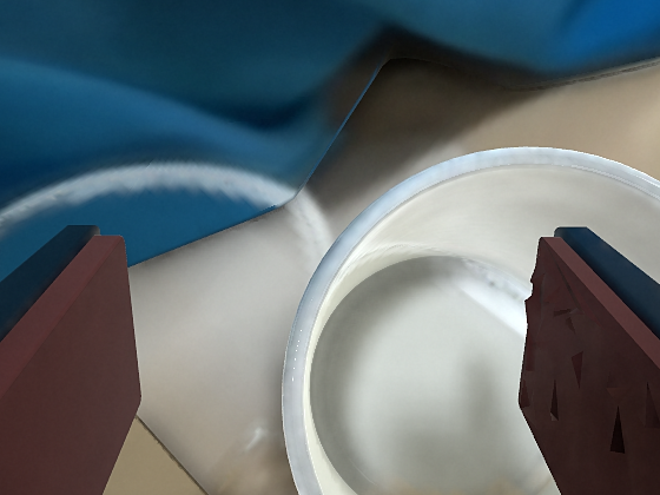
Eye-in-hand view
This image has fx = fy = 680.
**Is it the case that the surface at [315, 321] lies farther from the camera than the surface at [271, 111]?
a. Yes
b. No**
b

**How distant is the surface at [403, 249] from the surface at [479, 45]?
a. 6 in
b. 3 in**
b

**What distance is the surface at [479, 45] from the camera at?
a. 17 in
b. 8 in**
b

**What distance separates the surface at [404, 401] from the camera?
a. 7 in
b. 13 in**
a

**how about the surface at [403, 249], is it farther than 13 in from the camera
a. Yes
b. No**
b

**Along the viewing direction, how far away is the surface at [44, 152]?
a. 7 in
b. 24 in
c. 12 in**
a

